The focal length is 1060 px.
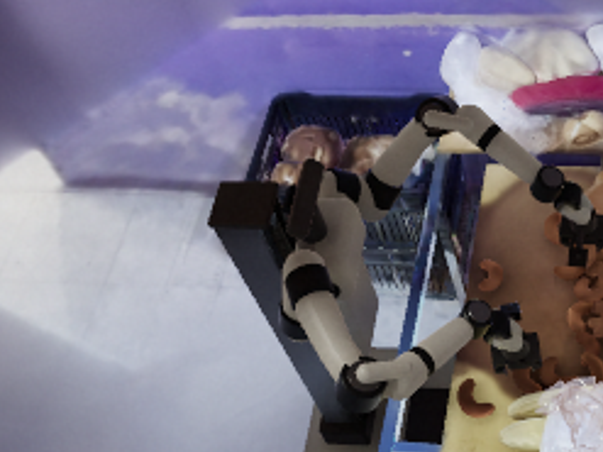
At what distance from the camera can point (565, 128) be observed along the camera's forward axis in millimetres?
2584

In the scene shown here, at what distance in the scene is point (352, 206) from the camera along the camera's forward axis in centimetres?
225.4

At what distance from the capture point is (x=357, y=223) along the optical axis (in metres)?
2.266

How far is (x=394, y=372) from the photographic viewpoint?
1939mm

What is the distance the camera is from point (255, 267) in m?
2.296

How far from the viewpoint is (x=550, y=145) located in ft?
8.501

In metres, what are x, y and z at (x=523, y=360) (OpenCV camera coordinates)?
(0.461, 0.279, 2.175)

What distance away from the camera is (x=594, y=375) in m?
2.231

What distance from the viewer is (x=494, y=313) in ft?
6.925

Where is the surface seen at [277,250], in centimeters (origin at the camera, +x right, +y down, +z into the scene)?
(-4.6, 4.9, 223.8)

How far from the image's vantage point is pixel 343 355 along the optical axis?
196.5cm

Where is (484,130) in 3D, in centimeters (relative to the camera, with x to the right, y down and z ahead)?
(39.0, -20.2, 222.5)
